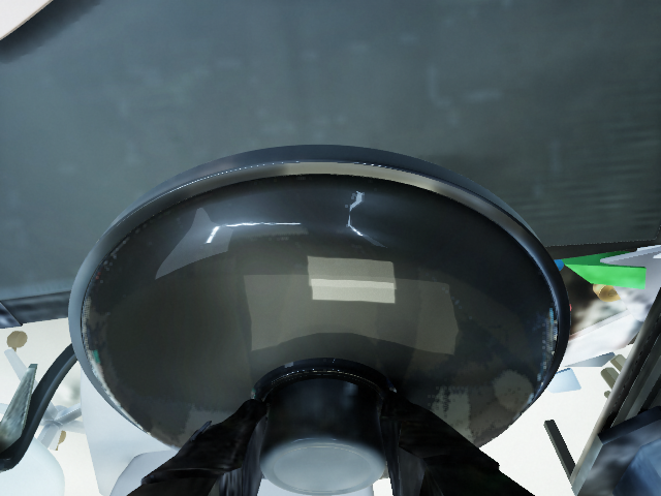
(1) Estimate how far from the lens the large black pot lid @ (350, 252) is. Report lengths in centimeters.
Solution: 7.0 cm.
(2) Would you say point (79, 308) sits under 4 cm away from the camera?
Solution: No.
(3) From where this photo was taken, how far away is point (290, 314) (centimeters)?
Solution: 7.7 cm.
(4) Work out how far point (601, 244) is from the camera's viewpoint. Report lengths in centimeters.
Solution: 21.2 cm.
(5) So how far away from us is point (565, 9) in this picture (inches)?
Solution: 5.8 in.
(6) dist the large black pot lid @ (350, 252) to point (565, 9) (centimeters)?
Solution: 14.3 cm.
